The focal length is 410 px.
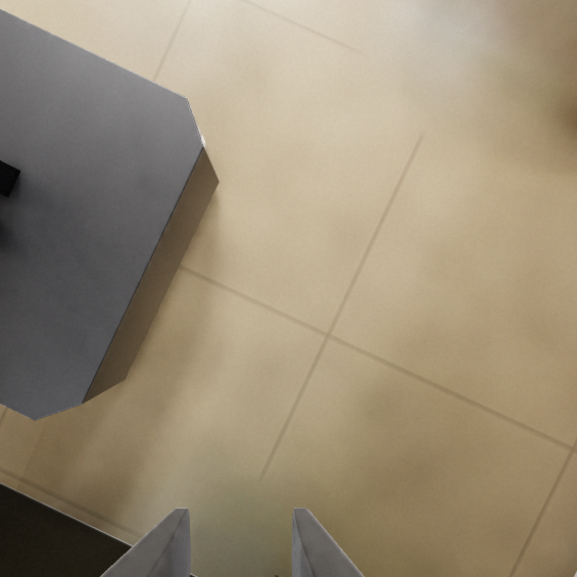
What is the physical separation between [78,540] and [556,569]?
1.05 meters

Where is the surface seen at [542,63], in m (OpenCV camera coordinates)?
(0.553, -0.491, 0.965)

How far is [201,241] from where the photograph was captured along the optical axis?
0.92 metres

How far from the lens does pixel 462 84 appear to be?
95.6 centimetres

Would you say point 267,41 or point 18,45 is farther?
point 267,41

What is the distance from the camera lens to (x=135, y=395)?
905mm

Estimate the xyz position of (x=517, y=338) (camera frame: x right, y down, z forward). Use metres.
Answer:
(0.504, 0.113, 0.949)

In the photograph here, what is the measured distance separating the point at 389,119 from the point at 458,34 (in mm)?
238

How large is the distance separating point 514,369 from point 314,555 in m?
1.02

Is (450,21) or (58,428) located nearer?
(58,428)

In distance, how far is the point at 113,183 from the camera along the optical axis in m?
0.68

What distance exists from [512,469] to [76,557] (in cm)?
95.1

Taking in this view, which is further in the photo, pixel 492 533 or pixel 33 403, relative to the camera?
pixel 492 533

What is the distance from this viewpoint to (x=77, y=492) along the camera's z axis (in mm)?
893

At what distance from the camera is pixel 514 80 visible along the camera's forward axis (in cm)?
96.1

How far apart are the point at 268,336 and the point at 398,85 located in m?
0.63

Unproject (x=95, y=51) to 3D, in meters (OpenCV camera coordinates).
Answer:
(-0.439, -0.534, 0.918)

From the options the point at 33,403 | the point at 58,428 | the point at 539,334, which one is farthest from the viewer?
the point at 539,334

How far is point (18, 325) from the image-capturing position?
663mm

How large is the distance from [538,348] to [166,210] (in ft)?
2.78

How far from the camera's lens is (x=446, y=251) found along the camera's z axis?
3.103 feet

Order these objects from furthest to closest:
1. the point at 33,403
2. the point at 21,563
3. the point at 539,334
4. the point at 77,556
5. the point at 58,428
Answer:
the point at 539,334 > the point at 58,428 > the point at 77,556 > the point at 21,563 > the point at 33,403

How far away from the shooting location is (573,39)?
3.180 feet
